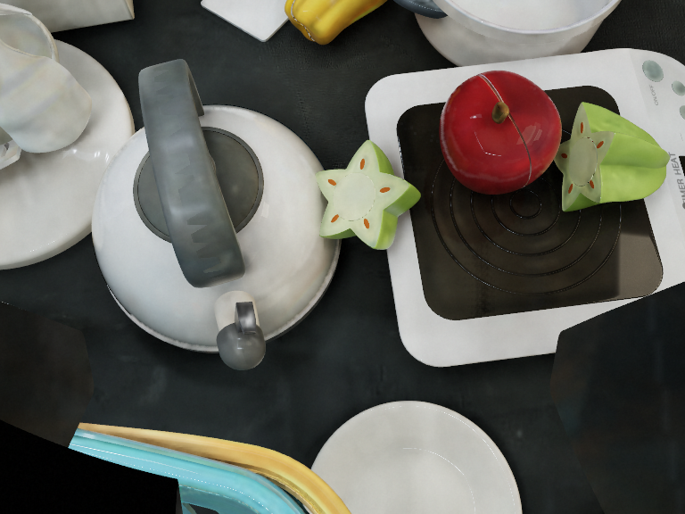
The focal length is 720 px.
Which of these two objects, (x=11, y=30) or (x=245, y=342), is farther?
(x=11, y=30)

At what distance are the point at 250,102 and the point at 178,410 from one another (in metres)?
0.17

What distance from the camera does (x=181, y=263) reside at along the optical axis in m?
0.27

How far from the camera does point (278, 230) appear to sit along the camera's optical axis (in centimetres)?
31.4

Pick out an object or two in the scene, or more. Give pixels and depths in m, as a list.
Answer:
- toy serving spoon [44, 119]: 0.352 m
- toy kettle [218, 294]: 0.312 m
- red apple [532, 113]: 0.304 m

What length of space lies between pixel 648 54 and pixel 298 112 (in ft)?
0.62

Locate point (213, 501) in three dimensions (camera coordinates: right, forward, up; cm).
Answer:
(-4.2, 23.5, -8.1)

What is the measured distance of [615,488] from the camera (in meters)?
0.09

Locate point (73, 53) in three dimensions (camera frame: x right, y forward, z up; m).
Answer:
(-0.152, 0.403, 0.115)

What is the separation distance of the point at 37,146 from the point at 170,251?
110 millimetres

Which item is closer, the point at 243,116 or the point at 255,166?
the point at 255,166

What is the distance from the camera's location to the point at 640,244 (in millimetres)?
342

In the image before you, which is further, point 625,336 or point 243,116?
point 243,116

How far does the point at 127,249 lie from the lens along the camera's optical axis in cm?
31.3

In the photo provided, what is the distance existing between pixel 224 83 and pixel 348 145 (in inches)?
3.20

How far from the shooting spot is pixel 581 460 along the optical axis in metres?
0.10

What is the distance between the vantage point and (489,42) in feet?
1.20

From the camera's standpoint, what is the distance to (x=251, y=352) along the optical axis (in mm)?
295
